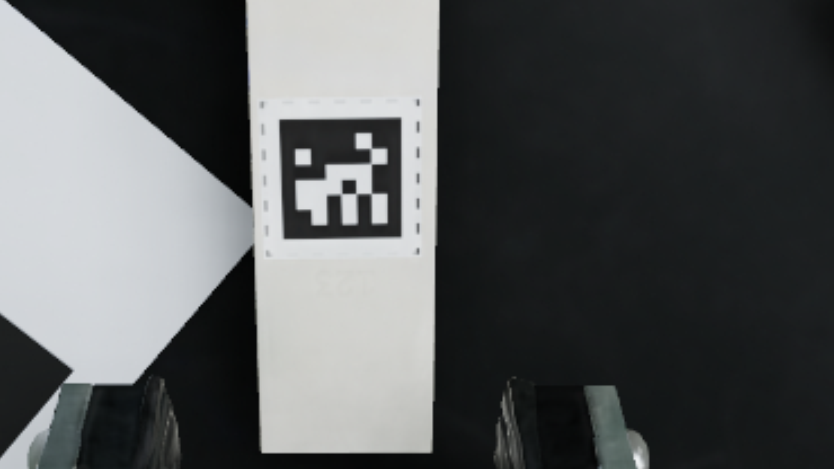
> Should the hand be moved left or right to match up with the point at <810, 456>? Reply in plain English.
right
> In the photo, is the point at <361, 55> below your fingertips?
No.
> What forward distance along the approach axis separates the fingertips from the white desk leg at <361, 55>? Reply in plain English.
Estimated 1.7 inches.
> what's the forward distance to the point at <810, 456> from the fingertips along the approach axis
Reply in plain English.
The point at <810, 456> is 1.2 inches ahead.
